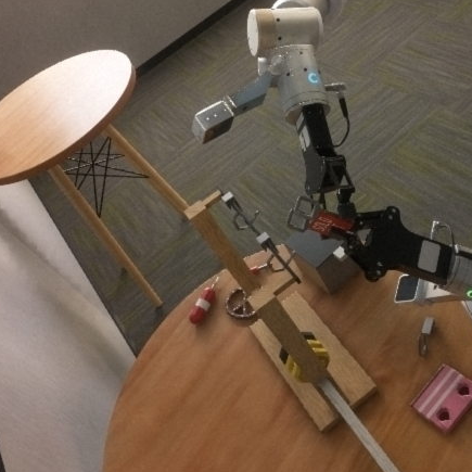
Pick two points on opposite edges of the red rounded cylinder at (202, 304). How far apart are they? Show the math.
True size ~ 9.7 cm
Edge pixels: (192, 323), (219, 276)
Size in pixels = sqrt((219 - 192)**2 + (323 - 276)**2) = 54 px
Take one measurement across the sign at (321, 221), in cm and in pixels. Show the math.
True size ~ 7.2 cm
Edge pixels: (292, 210), (347, 231)
Size in pixels = sqrt((347 - 292)**2 + (231 - 210)**2) = 59 px
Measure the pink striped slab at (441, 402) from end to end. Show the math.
True size ~ 7.4 cm
Edge pixels: (428, 420), (463, 375)
Size in pixels = sqrt((463 - 428)**2 + (420 - 375)**2) = 57 px
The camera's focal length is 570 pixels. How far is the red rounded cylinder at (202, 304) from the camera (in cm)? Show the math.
Depth = focal length * true size / size in pixels = 570 * 9.7 / 54 = 102.4 cm
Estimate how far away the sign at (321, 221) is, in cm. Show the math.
Depth = focal length * true size / size in pixels = 570 * 7.2 / 59 = 69.6 cm
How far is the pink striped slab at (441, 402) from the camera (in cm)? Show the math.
Depth = focal length * true size / size in pixels = 570 * 7.4 / 57 = 74.0 cm
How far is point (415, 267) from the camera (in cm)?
66.5
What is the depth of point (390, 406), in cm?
77.3
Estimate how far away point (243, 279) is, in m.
0.832
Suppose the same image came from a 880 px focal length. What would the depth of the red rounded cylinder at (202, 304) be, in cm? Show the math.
Depth = focal length * true size / size in pixels = 880 * 9.7 / 54 = 158.1 cm
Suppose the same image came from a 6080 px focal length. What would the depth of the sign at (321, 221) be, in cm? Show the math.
Depth = focal length * true size / size in pixels = 6080 * 7.2 / 59 = 742.0 cm
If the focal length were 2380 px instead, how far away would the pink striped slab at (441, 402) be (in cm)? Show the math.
Depth = focal length * true size / size in pixels = 2380 * 7.4 / 57 = 309.0 cm
